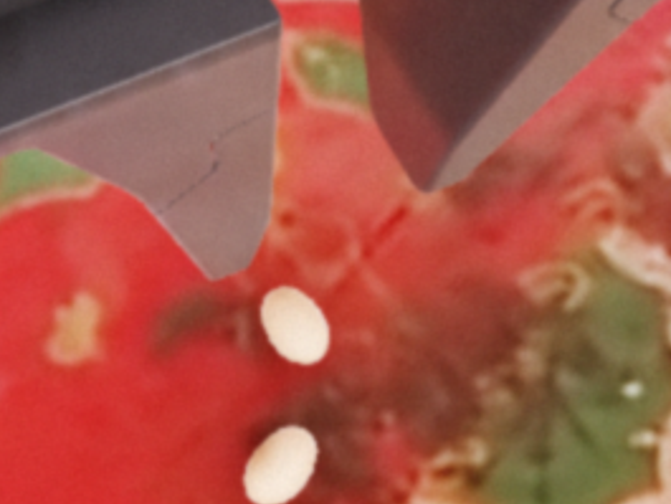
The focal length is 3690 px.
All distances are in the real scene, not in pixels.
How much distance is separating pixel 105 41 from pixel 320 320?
0.129m

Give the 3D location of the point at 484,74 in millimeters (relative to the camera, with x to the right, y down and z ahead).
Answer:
(12, -15, 305)

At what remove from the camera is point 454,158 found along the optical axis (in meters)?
0.320

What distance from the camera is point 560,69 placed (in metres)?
0.306

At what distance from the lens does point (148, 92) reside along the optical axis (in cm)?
25.5

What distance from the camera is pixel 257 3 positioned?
10.07 inches

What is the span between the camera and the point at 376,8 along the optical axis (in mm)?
322

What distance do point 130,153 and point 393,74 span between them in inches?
2.33

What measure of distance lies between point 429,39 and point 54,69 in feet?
0.219

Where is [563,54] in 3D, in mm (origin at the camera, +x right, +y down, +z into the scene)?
(19, -16, 301)

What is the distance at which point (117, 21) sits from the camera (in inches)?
10.04

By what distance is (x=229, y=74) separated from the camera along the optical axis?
0.260 m

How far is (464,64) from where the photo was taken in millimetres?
308
